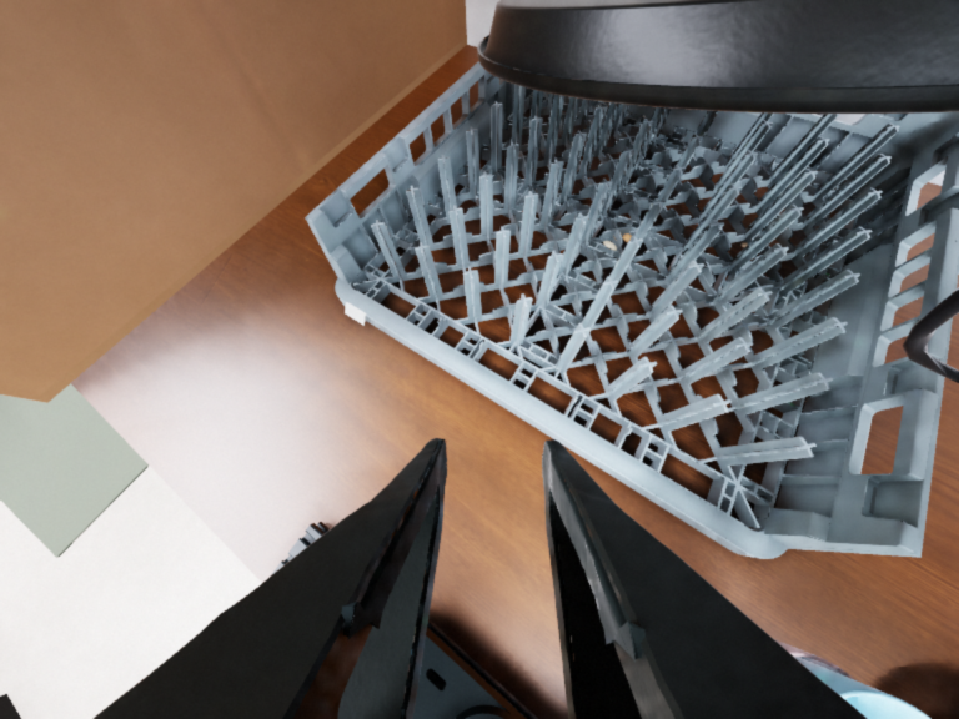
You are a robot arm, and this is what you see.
<question>For alignment with the point at (327,283), what lateral step should the arm take? Answer in centimetres. Roughly is fine.</question>
<answer>21 centimeters to the left.</answer>
<question>Up or down, going by the wrist camera, to point the end effector at the point at (461,161)?</question>
<answer>Up.</answer>
<question>What is the Euclidean distance from the gripper fingertips to the point at (240,413)? Answer in centimetres. Roughly is fine.</question>
<answer>35 centimeters.</answer>
